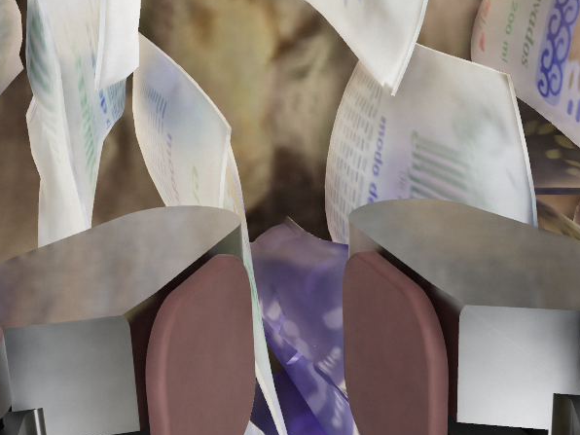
From the viewpoint of this photo, the spot at pixel <178, 240> is 127 millimeters away.
Along the viewing axis, the spot at pixel <258, 177> lies beyond the spot at pixel <406, 271> by 271 millimeters.
Of the pair the spot at pixel <523, 336> and the spot at pixel <305, 315>, the one farther out is the spot at pixel <305, 315>.
Between the spot at pixel <238, 336> and the spot at pixel <522, 194>, the more distant from the lens is the spot at pixel <522, 194>.
The Euclidean distance from the spot at pixel <258, 177> to the spot at pixel <238, 336> measures 258 millimeters.
The actual distance between the spot at pixel <522, 194> and the spot at pixel <406, 271> is close to 111 millimeters.
